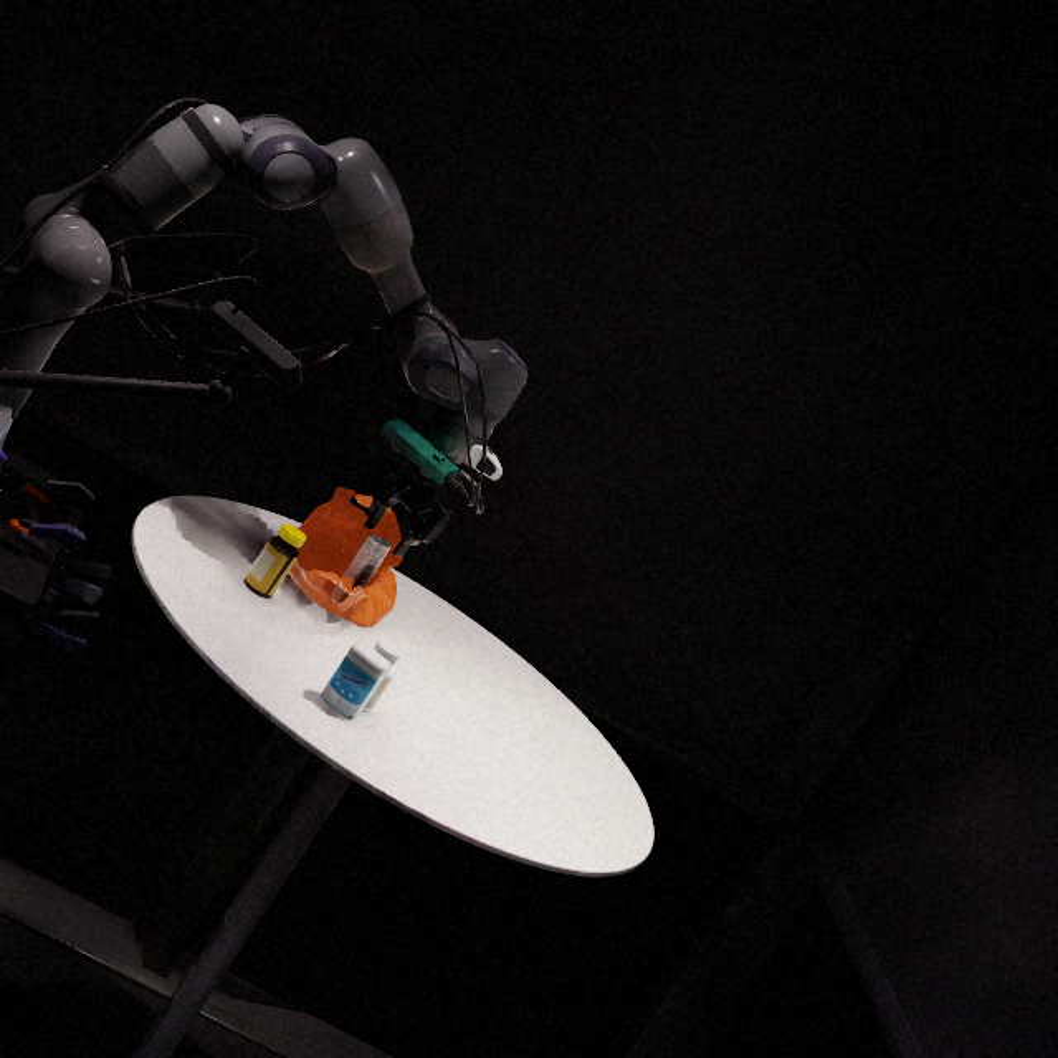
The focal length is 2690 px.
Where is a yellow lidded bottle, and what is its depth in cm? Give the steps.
Location: (268, 567)
Edges: (254, 593), (287, 542)
Size in pixels = sqrt((287 - 254)**2 + (593 - 542)**2) = 61 px
Real size ~ 9.0 cm
Depth = focal length * real size / size in pixels = 2690 * 9.0 / 61 = 396.9 cm
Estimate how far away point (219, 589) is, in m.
3.844
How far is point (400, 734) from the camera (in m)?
3.766
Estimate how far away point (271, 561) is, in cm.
389.5
